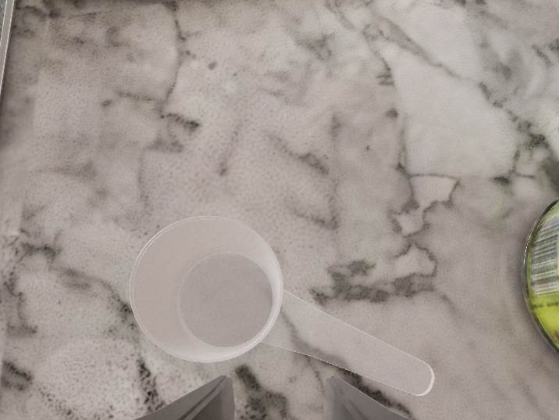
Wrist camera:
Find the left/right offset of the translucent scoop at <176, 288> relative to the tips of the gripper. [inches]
left: 1.7 inches
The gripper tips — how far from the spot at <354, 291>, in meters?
roughly 0.088 meters
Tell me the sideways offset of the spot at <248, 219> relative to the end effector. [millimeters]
left: 14 millimeters
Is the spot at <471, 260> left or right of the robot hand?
right
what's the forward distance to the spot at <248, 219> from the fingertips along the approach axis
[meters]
roughly 0.097 meters
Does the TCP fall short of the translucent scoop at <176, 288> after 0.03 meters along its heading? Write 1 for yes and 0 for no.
1
